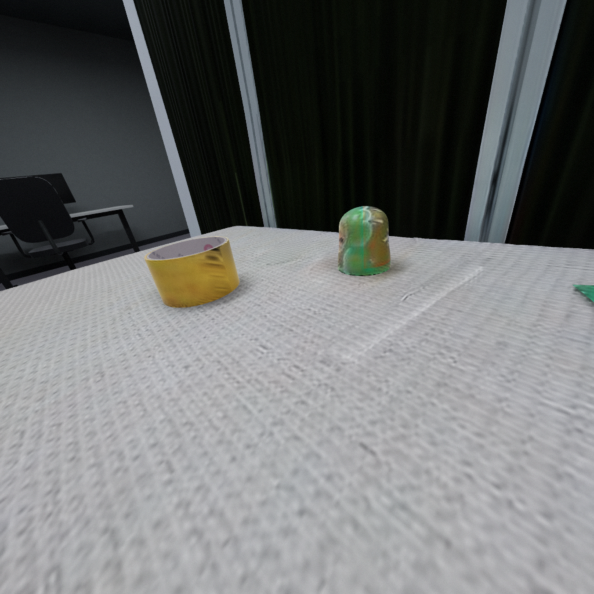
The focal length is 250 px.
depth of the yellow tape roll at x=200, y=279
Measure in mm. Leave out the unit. 240
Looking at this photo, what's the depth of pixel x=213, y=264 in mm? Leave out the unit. 243
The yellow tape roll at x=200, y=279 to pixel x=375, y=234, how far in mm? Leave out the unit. 177
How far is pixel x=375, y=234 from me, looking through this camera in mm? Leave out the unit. 243
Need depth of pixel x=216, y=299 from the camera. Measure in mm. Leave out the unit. 254
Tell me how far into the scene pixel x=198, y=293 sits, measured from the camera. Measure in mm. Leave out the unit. 244
